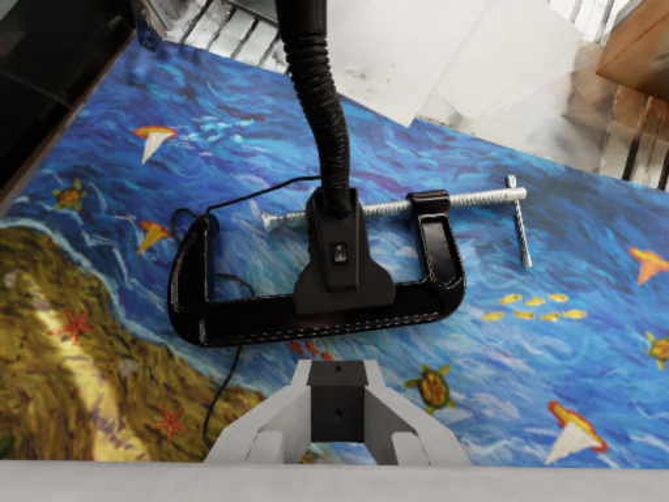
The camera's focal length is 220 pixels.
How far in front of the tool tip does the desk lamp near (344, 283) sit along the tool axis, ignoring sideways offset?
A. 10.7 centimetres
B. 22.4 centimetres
A
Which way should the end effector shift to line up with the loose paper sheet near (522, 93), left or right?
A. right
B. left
A
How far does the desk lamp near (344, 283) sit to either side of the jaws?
0.5 centimetres right
